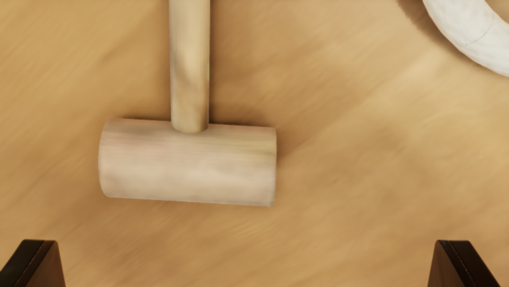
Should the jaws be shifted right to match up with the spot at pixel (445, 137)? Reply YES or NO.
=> YES
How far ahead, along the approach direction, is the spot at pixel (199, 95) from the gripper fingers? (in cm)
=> ~5.9 centimetres
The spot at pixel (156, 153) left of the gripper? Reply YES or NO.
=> YES
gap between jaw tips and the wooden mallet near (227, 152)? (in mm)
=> ~52 millimetres
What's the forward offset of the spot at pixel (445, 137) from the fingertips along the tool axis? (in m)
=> ~0.076 metres
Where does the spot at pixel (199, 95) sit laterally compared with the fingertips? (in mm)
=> 17 millimetres to the left
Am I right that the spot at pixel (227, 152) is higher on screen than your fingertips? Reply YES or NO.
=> YES
